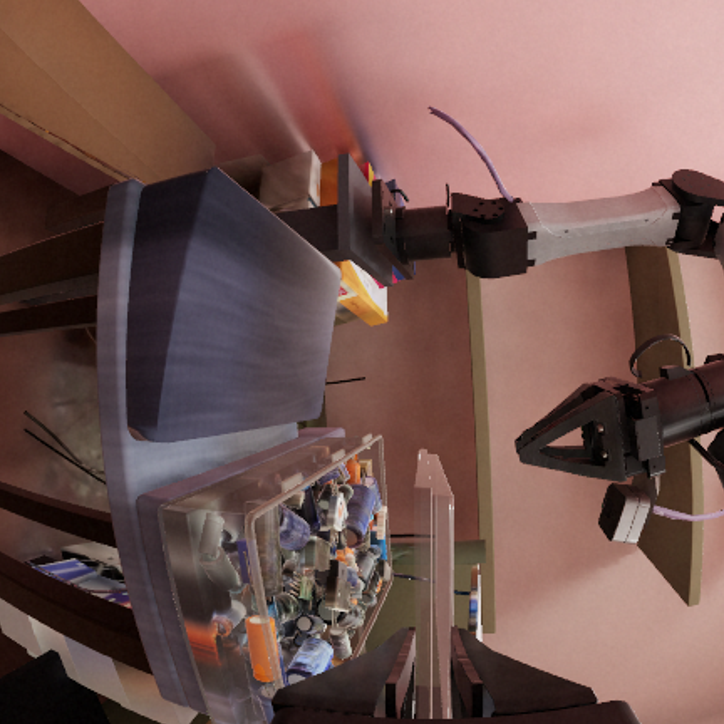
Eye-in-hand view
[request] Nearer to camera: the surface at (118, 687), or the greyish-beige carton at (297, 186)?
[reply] the surface at (118, 687)
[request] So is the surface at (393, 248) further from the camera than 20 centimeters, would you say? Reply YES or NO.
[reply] YES
